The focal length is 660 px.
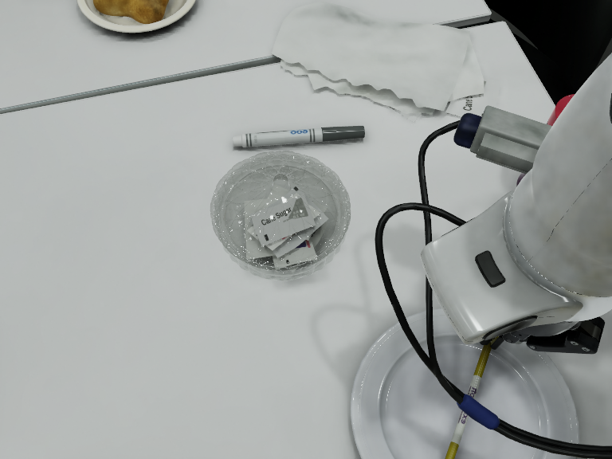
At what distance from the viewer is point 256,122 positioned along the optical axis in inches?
28.12

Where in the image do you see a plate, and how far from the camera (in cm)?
(89, 12), 76.9 cm

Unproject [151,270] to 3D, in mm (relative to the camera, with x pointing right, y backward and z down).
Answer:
(-146, -622, 39)

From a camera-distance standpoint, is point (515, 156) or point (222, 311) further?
point (222, 311)

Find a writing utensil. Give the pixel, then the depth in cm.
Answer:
(476, 378), 55.6 cm

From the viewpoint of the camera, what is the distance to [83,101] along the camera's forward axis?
28.44 inches

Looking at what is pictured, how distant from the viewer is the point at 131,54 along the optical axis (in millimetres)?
759

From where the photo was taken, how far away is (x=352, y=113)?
724mm

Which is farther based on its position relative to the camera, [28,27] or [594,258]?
[28,27]

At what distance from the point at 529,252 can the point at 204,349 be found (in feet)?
1.063

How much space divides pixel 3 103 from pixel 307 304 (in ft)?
1.335

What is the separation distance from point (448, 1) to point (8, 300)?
1.998 feet

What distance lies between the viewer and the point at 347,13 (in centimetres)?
79.2

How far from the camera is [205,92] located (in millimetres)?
733

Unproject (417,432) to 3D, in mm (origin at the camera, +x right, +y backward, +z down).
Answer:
(93, -551, 170)

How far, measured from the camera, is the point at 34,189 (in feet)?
2.178

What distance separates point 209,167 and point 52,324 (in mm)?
217

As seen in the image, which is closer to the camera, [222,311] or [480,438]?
[480,438]

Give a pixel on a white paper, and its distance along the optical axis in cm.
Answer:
(361, 52), 76.4 cm

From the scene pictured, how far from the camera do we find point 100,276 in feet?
2.025

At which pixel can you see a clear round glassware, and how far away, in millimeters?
(288, 211), 561 millimeters
